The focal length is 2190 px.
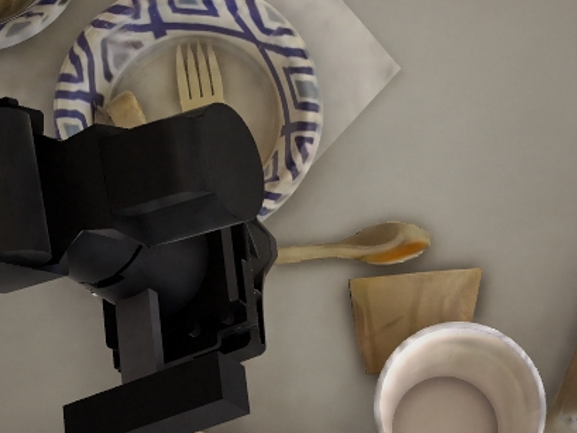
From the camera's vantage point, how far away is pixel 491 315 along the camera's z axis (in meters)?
1.26

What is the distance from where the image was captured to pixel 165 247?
1.07 meters

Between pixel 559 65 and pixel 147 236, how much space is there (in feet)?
1.21

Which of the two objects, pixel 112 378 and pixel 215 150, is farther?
pixel 112 378

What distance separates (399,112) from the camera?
1286 mm

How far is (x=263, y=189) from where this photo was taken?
103.2cm

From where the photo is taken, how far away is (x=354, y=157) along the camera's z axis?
1.28 metres

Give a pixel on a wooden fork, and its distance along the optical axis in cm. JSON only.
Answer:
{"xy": [208, 96], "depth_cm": 127.5}

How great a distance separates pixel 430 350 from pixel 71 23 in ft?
0.98

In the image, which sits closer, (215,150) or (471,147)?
(215,150)

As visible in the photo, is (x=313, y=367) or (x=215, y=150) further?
(x=313, y=367)

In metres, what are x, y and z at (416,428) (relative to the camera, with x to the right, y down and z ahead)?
(0.073, 0.120, 1.241)

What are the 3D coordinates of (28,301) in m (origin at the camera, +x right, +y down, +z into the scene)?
(-0.149, 0.049, 1.263)

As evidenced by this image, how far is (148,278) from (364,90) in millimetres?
264

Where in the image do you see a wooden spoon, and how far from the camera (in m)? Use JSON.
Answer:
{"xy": [402, 248], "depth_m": 1.266}

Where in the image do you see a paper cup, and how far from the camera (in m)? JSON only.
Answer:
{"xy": [454, 374], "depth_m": 1.242}

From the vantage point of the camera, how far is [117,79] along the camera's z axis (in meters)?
1.28

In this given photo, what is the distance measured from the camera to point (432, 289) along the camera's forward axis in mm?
1251

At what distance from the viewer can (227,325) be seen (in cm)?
108.9

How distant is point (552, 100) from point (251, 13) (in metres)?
0.19
